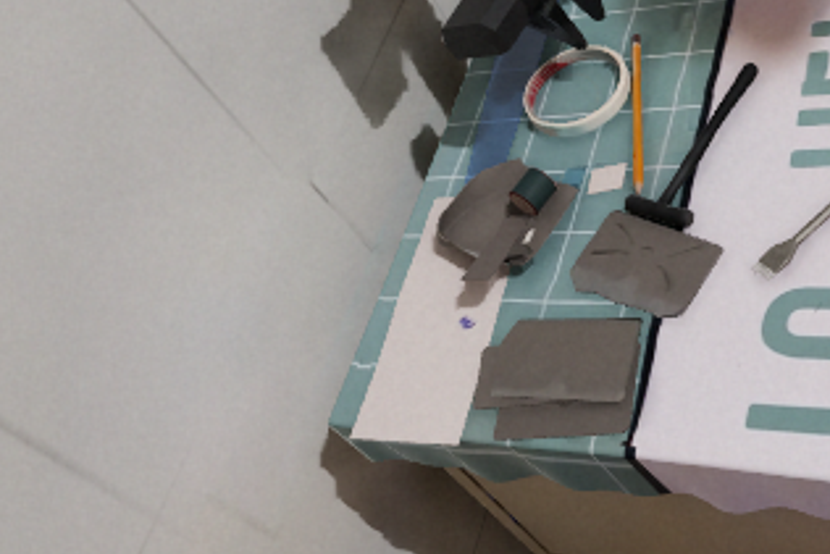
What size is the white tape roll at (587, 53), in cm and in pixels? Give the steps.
Physical span: about 8.6 cm
Edge pixels: (529, 115), (625, 67)
Span in the image = sqrt((625 - 529)^2 + (115 - 67)^2) = 107 px
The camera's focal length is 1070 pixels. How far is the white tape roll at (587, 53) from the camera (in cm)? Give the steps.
Distance = focal length * physical span / span in the image = 1070 * 8.6 / 107 = 86.0 cm
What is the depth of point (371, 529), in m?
0.880
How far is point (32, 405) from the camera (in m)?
0.603
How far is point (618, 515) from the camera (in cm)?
83.8
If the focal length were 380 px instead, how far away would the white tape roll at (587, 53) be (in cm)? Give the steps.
Distance = focal length * physical span / span in the image = 380 * 8.6 / 107 = 30.5 cm
